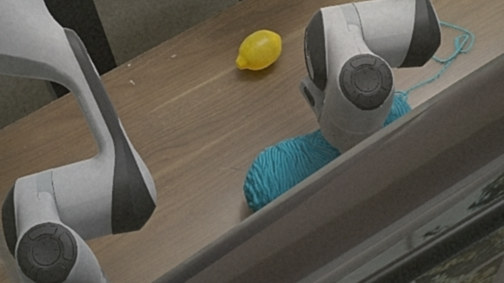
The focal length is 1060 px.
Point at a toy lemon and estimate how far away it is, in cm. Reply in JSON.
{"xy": [258, 44], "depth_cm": 173.4}
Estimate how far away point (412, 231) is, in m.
0.886
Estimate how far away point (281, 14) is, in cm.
183.0
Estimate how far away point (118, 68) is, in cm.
180.9
